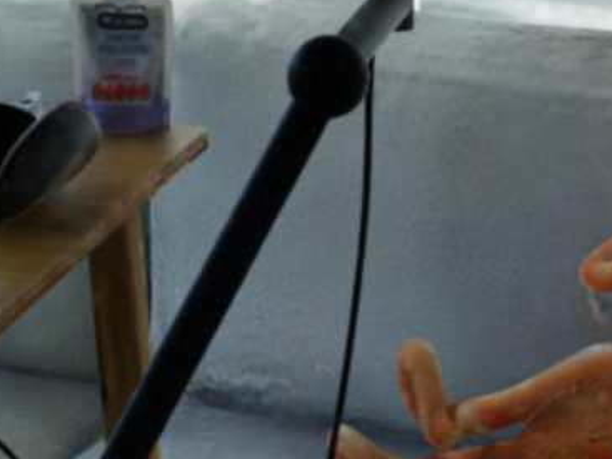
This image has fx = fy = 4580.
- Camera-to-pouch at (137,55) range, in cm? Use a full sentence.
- The camera sees the pouch at (137,55) at a depth of 352 centimetres.
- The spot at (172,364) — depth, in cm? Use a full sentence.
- The spot at (172,364) appears at a camera distance of 260 centimetres.
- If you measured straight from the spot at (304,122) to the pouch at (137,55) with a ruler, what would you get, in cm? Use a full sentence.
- The Euclidean distance from the spot at (304,122) to the pouch at (137,55) measures 94 centimetres.
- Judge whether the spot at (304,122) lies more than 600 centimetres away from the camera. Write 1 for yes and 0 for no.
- 0
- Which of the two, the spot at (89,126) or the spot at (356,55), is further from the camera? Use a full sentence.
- Given the spot at (89,126) and the spot at (356,55), the farther one from the lens is the spot at (89,126).
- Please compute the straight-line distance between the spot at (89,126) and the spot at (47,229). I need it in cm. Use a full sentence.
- A straight line from the spot at (89,126) to the spot at (47,229) would be 9 centimetres long.
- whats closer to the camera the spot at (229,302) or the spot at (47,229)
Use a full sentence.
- Depth-wise, of the spot at (229,302) and the spot at (47,229), the nearer is the spot at (229,302).
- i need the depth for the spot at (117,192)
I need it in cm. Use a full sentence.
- Along the camera's viewing axis, the spot at (117,192) is 341 centimetres out.
